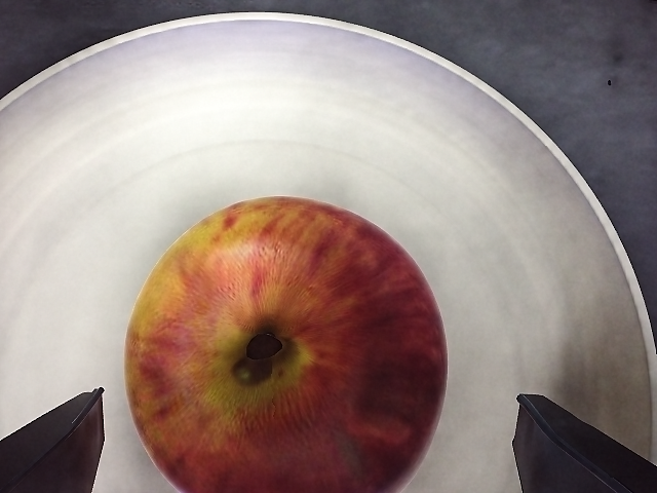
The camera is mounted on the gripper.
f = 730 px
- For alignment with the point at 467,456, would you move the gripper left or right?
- right
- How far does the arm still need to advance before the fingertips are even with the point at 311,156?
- approx. 103 mm
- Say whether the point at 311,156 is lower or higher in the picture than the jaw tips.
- higher
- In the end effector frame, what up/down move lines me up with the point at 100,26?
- up by 66 mm
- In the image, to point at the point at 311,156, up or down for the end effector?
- up
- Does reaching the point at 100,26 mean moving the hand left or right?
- left
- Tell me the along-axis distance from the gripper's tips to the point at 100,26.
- approx. 135 mm
